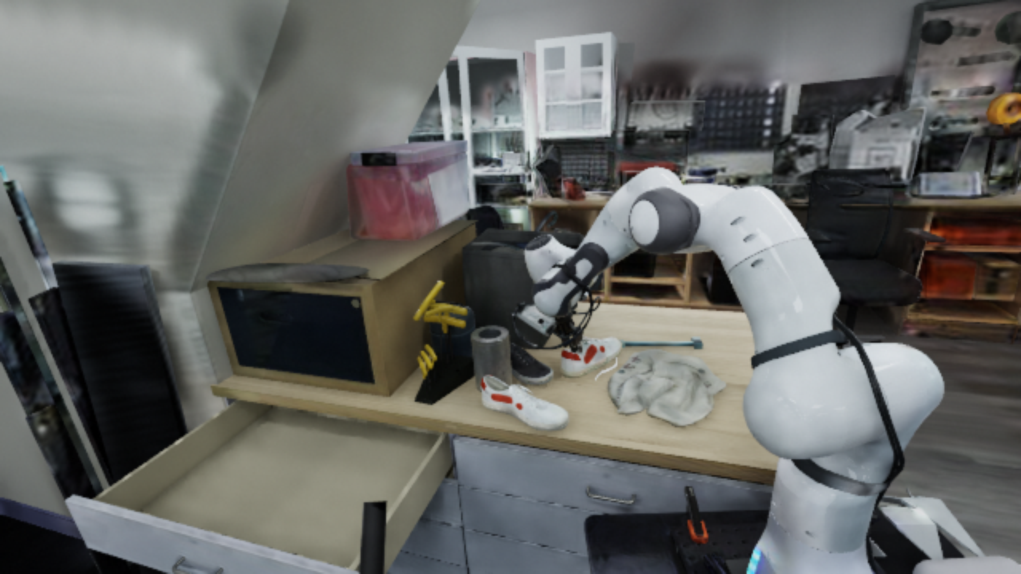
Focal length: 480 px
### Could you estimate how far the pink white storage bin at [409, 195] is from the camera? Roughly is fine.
approx. 5 ft

